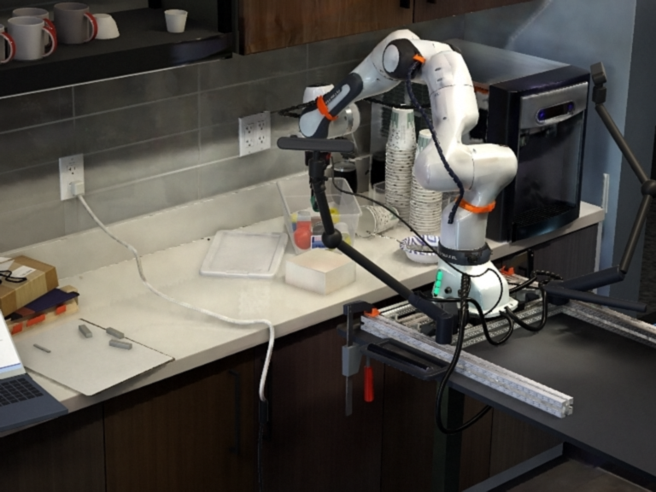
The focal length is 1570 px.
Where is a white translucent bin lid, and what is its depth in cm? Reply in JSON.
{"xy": [233, 253], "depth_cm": 428.5}
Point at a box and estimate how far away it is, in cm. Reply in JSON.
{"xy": [59, 308], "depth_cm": 384.9}
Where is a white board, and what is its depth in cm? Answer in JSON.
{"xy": [84, 361], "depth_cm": 361.0}
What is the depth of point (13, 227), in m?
3.98
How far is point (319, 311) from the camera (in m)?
3.95
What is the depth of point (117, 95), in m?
4.09
